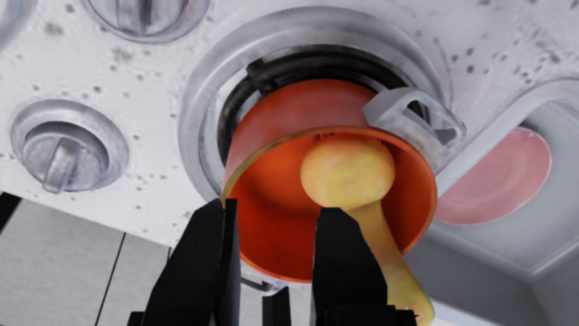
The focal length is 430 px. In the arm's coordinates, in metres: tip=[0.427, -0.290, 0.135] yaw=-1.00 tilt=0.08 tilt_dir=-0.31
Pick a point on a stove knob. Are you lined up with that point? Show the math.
Stove knob: at (68, 167)
Going straight down, the gripper lands at: (271, 108)
Error right in the image ~ -0.094 m
Error up in the image ~ -0.029 m
Image right, in the arm's axes = (cos(yaw), sin(yaw)) = (cos(-1.00), sin(-1.00)) = (0.540, -0.841)
Image up, in the arm's axes = (-sin(yaw), cos(yaw)) = (0.841, 0.540)
Move = error right * image right + error up * image up = -0.094 * (0.540, -0.841) + (-0.029) * (0.841, 0.540) = (-0.075, 0.063) m
Goal = tip + move = (0.427, -0.290) + (-0.075, 0.063) = (0.352, -0.227) m
Distance to move = sqrt((-0.075)**2 + 0.063**2) = 0.098 m
Lined up (within 0.02 m)? 0.098 >= 0.02, so no
